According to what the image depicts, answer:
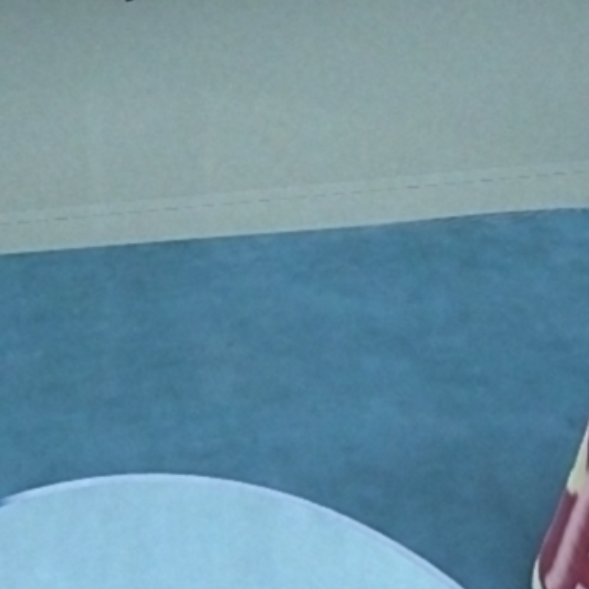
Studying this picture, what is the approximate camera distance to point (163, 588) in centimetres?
8.7

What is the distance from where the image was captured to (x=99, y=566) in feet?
0.273

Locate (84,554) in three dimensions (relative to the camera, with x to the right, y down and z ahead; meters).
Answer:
(-0.020, 0.025, 0.082)

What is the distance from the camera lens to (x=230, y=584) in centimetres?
8.6

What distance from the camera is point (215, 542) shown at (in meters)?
0.083

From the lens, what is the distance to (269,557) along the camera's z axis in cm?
8.3

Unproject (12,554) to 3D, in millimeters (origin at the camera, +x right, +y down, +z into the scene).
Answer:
(-26, 24, 77)

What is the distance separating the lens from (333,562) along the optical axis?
0.080 m

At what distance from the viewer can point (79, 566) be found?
0.082 metres

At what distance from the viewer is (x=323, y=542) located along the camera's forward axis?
79mm

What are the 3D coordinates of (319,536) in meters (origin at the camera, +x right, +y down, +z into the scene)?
(0.002, 0.022, 0.079)

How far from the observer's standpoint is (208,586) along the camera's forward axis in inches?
3.41
